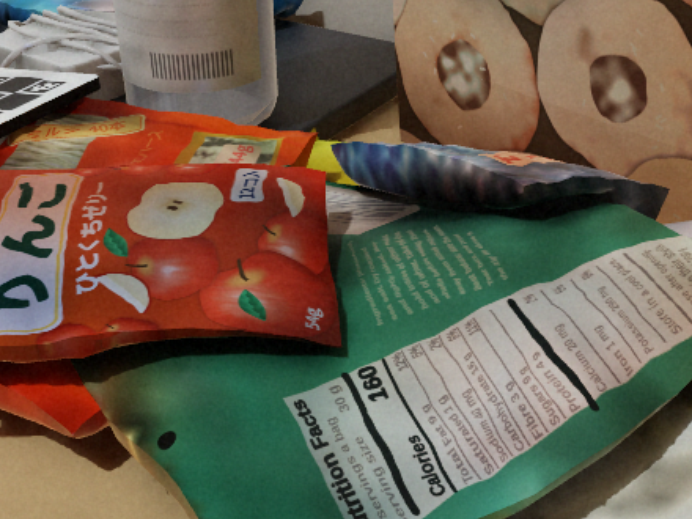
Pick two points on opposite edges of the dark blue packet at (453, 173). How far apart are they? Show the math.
Real size ≈ 13.2 cm
Endpoints: (336, 159), (664, 200)
Size in the image = √((664 − 336)² + (200 − 159)²) = 331 px
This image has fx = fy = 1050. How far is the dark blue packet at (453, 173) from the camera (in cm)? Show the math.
Depth = focal length × real size ÷ size in the image = 1050 × 13.2 ÷ 331 = 41.9 cm
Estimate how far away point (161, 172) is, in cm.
40.1
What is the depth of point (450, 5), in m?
0.491
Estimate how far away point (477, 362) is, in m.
0.321
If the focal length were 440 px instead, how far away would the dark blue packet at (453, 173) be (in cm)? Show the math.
Depth = focal length × real size ÷ size in the image = 440 × 13.2 ÷ 331 = 17.5 cm
